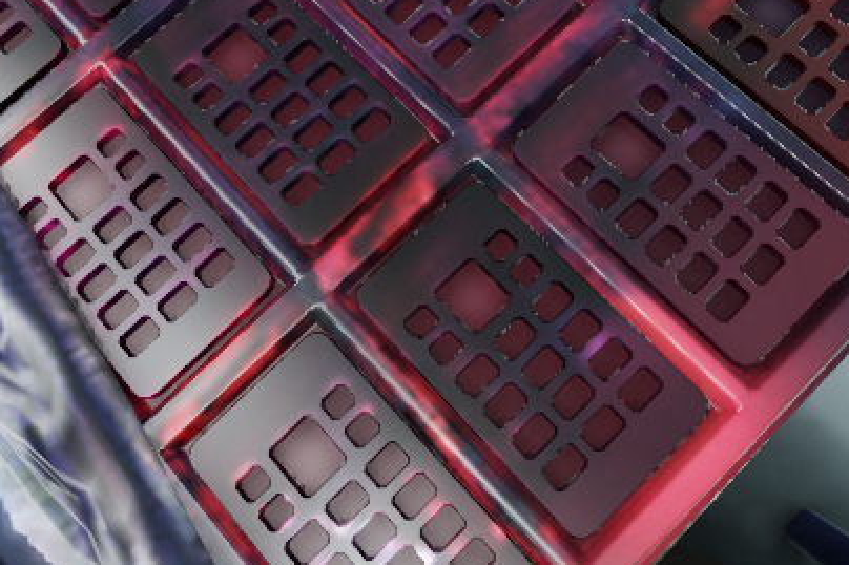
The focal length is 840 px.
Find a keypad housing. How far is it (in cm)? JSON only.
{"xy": [47, 148], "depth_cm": 30.5}
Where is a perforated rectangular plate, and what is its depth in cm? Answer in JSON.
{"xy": [595, 91], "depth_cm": 28.9}
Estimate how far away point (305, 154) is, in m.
0.293
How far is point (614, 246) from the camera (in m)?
0.273
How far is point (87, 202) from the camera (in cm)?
30.2
